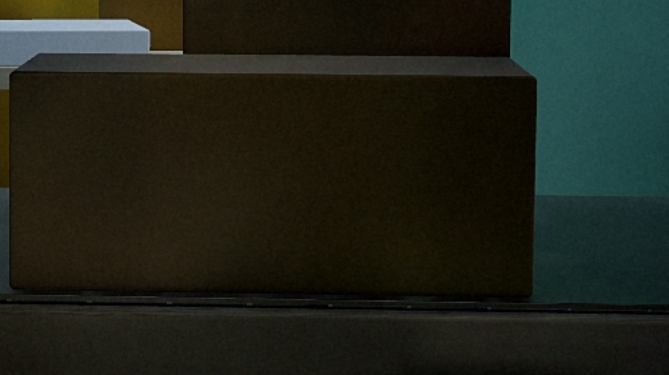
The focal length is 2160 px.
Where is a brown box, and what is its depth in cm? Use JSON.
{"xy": [82, 215], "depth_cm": 107.4}
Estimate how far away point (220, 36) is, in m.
1.192
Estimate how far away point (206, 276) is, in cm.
107.3
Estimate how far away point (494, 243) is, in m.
1.063
